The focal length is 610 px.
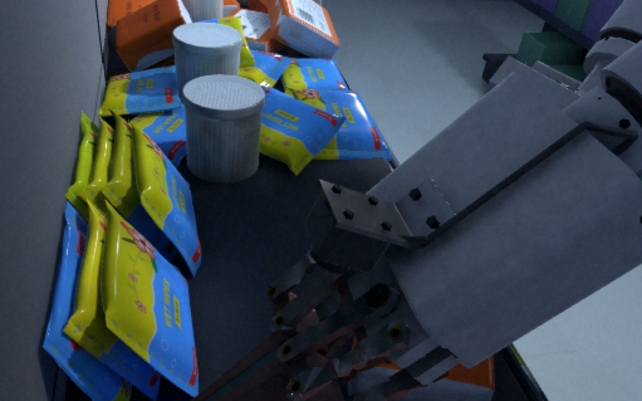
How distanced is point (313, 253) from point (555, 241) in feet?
0.272

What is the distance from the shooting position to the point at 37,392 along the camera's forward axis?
0.301 metres

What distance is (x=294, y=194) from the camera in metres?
0.586

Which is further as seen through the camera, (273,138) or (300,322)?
(273,138)

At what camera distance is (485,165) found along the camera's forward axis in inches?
8.88

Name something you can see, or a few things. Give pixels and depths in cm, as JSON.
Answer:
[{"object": "orange tissue pack", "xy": [152, 43], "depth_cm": 74.1}]

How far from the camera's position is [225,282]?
473mm

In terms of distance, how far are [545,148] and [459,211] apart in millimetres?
36

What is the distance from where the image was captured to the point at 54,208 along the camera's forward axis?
37.8 cm

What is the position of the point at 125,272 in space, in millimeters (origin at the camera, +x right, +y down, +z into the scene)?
(-122, 44, 371)

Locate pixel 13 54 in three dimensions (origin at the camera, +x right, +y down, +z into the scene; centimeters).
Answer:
(-15.0, -7.1, 29.6)

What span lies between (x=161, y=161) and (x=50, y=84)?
5.06 inches

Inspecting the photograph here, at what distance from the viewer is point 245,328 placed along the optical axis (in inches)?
17.09

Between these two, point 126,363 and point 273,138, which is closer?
point 126,363

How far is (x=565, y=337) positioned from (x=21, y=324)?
187.4cm

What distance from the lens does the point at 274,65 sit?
789mm

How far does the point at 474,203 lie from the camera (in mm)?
212

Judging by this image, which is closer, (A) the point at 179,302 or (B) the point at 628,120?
(B) the point at 628,120
